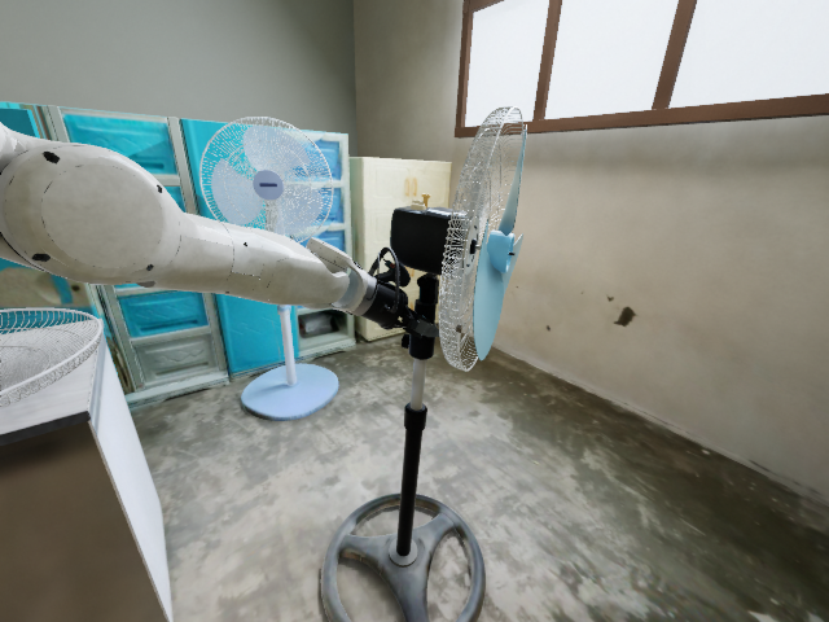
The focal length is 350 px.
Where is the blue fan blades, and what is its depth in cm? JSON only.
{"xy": [491, 288], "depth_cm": 59.3}
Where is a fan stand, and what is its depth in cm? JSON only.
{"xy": [406, 574], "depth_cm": 88.7}
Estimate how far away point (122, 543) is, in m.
0.638
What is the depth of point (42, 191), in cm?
21.9
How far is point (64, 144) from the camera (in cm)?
23.2
